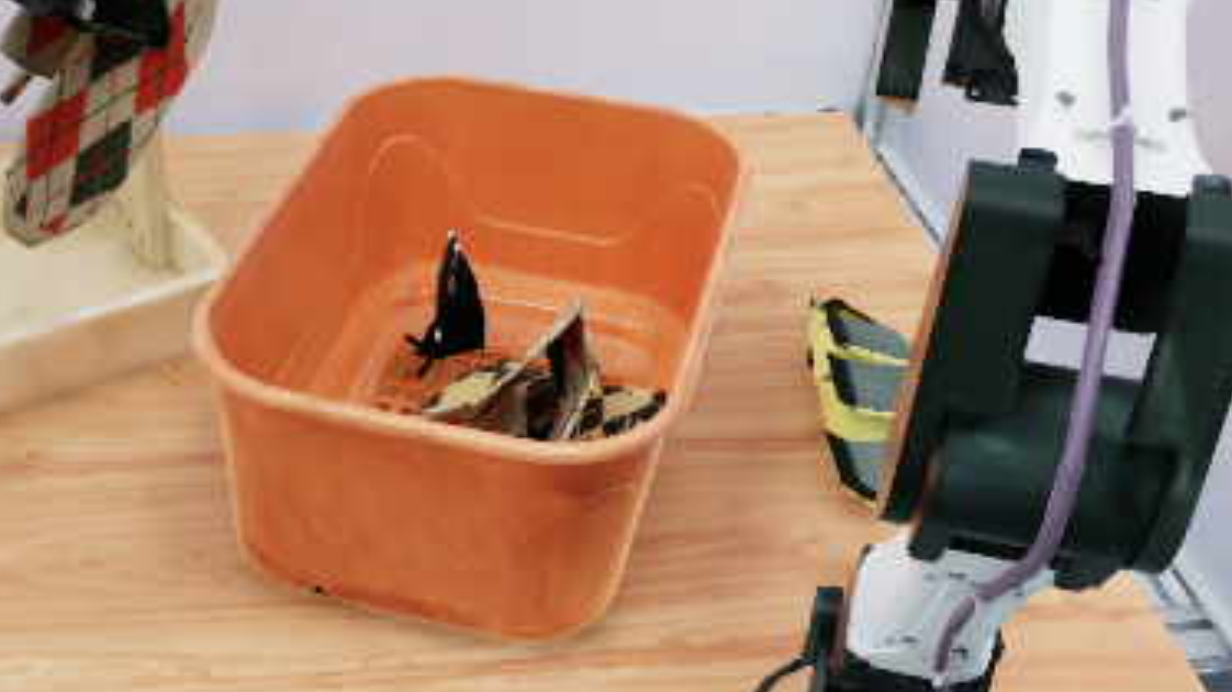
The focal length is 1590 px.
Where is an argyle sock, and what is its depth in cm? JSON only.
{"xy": [571, 370], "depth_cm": 100.6}
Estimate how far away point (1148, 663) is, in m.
0.93
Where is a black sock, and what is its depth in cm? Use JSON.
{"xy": [466, 317], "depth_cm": 109.5}
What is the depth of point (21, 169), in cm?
80.3
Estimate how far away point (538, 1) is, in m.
1.36
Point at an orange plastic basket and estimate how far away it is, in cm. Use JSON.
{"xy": [436, 555], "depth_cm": 88.5}
